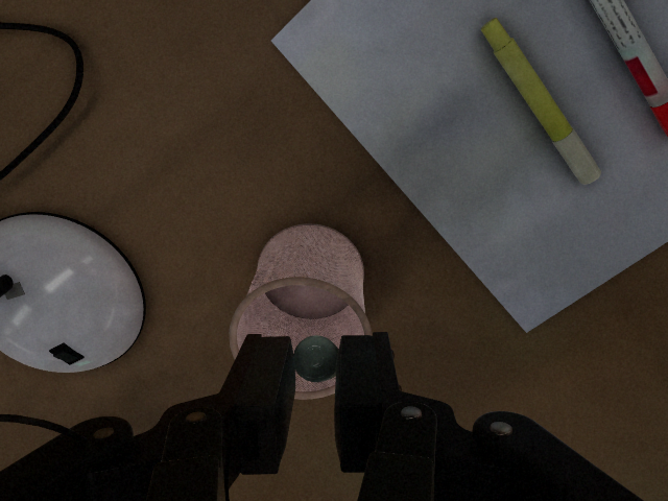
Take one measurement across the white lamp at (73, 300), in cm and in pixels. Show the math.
Real span ≈ 12.6 cm
Endpoints: (73, 219), (73, 372)
Apparent span = 372 - 219 = 153 px
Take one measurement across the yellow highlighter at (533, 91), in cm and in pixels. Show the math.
Real span ≈ 9.1 cm
Endpoints: (487, 22), (564, 137)
Apparent span = √((564 - 487)² + (137 - 22)²) = 138 px
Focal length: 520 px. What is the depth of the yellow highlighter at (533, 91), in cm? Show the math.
Depth = focal length · real span / apparent span = 520 · 9.1 / 138 = 34.3 cm
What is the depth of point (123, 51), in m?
0.347
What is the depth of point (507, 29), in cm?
33.3
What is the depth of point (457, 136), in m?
0.361
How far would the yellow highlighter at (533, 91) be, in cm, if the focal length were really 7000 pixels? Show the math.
Depth = focal length · real span / apparent span = 7000 · 9.1 / 138 = 461.6 cm
